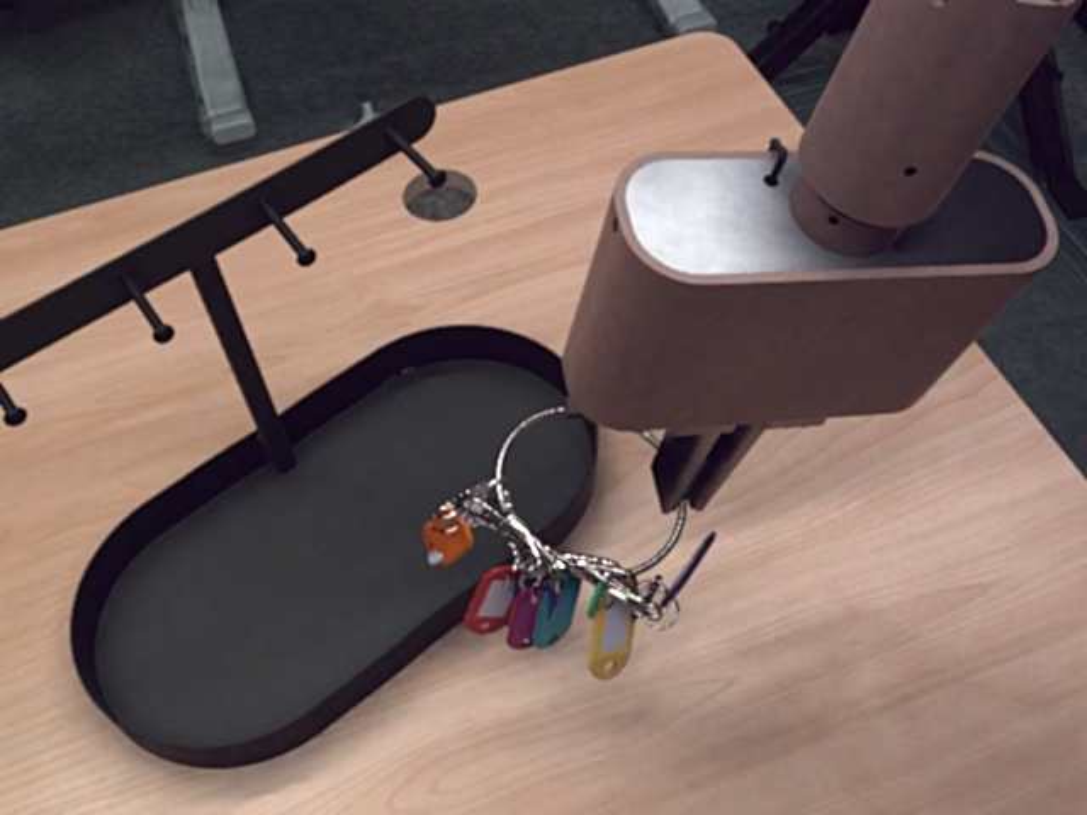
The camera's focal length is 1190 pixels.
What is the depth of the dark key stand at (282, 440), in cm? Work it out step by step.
True span ≈ 23.1 cm
Edges: (169, 229), (405, 667)
Span in pixels = √((405 − 169)² + (667 − 229)²) = 498 px
Distance from the camera = focal length × true span / span in pixels = 1190 × 23.1 / 498 = 55.2 cm
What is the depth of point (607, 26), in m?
1.944
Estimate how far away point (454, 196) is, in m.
0.813
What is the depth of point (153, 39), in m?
1.968
